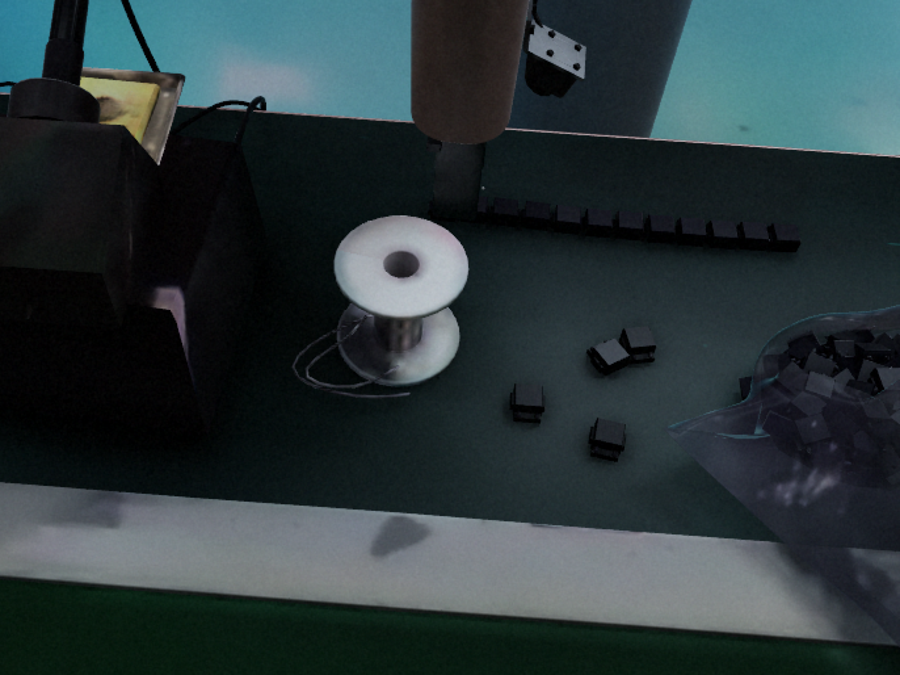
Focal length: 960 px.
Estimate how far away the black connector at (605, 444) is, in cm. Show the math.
Physical span ~ 2.1 cm
Edge pixels: (602, 459), (611, 420)
Apparent span = sqrt((611 - 602)**2 + (459 - 420)**2) = 40 px
Depth = focal length * physical span / apparent span = 960 * 2.1 / 40 = 50.4 cm
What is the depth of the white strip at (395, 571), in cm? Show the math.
Physical span ~ 5.0 cm
Edge pixels: (392, 610), (400, 512)
Apparent span = sqrt((400 - 392)**2 + (610 - 512)**2) = 98 px
Depth = focal length * physical span / apparent span = 960 * 5.0 / 98 = 49.0 cm
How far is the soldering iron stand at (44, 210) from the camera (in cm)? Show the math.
Physical span ~ 10.3 cm
Edge pixels: (23, 321), (70, 82)
Apparent span = sqrt((70 - 23)**2 + (321 - 82)**2) = 244 px
Depth = focal length * physical span / apparent span = 960 * 10.3 / 244 = 40.5 cm
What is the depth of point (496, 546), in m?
0.467
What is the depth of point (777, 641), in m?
0.447
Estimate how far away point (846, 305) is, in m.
0.568
